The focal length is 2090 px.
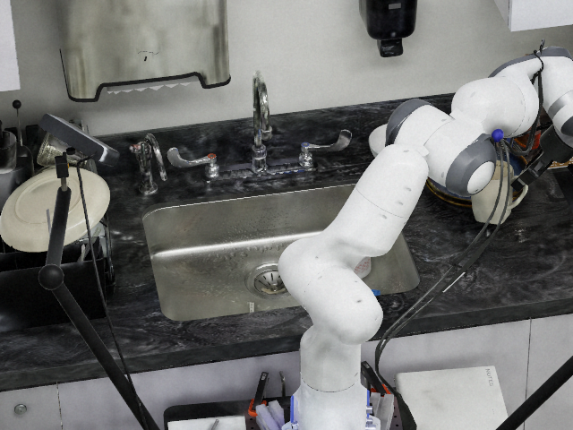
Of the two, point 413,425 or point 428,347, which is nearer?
point 413,425

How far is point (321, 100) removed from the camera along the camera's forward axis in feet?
14.856

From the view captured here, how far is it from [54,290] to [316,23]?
3.721 feet

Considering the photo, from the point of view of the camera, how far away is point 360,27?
443.4 cm

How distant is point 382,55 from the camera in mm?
4373

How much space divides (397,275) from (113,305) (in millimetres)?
638

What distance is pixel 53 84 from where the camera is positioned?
4.377 meters

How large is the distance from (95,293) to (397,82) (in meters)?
0.873

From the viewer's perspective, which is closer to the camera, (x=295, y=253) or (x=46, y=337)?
(x=295, y=253)

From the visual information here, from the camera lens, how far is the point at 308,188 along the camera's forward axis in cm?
449.4

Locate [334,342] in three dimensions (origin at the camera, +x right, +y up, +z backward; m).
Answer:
(0.085, -0.227, -3.708)

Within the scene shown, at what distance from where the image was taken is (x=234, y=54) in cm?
441.5

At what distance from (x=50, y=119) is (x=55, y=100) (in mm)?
702

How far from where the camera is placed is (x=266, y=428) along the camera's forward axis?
157.37 inches

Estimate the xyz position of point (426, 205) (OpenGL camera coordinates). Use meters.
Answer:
(0.297, 0.020, -4.422)

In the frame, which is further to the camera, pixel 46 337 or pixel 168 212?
pixel 168 212

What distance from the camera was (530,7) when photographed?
408.3 centimetres
